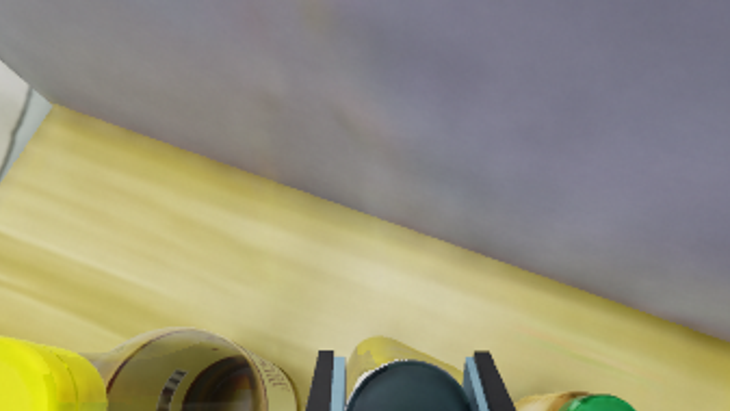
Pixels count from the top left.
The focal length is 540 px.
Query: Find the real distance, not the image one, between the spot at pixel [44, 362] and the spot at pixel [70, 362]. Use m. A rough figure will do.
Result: ~0.01m
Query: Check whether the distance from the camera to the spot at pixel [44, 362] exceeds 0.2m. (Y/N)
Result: N
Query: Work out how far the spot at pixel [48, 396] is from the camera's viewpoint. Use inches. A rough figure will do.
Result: ~3in
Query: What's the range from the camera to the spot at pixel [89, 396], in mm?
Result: ~101mm
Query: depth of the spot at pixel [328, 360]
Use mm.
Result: ~136mm
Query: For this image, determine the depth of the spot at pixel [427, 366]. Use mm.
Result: ~128mm
